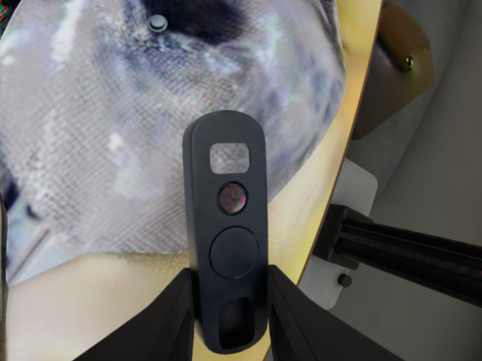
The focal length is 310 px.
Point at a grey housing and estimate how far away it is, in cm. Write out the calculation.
Pixel: (221, 259)
Opposite edges: (186, 233), (267, 230)
Apparent span = √((267 - 186)² + (233 - 230)²) = 81 px
Physical span ≈ 2.9 cm
Distance = focal length × physical span / apparent span = 310 × 2.9 / 81 = 11.1 cm
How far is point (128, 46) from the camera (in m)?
0.15
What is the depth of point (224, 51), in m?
0.16
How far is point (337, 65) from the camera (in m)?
0.18
